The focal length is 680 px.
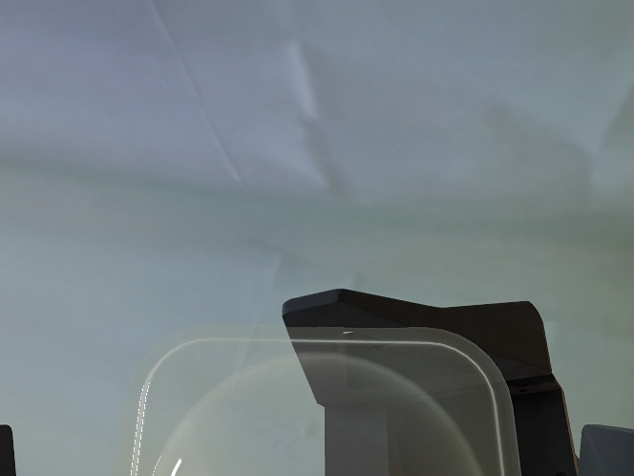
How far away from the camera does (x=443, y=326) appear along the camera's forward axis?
0.153 metres

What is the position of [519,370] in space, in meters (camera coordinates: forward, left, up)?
(0.177, -0.052, -0.034)

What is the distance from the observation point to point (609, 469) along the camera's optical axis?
0.109 meters

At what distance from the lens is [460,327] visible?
15.8 centimetres

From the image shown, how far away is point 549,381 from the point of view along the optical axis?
19.6 centimetres

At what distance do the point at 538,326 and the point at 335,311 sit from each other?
0.072 metres

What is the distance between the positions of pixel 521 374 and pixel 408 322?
52 mm

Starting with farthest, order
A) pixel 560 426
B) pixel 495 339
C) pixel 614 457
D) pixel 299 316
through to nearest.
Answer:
pixel 560 426 > pixel 495 339 > pixel 299 316 > pixel 614 457

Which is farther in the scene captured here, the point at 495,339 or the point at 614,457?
the point at 495,339

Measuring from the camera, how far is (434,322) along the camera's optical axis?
15.2 cm

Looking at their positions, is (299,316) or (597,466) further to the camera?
(299,316)

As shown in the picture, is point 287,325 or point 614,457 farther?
point 287,325

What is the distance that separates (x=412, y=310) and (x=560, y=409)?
7.8 centimetres

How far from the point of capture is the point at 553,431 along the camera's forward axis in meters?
0.196

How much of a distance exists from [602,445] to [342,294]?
5.3 centimetres

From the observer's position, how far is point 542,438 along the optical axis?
0.197m

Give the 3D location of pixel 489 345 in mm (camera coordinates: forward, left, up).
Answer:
(163, -41, -26)

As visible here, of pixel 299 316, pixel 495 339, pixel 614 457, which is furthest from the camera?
pixel 495 339

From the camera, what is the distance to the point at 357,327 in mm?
145

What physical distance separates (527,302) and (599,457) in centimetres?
7.5

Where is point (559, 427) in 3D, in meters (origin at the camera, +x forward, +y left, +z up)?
(0.196, -0.069, -0.054)

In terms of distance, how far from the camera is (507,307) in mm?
176
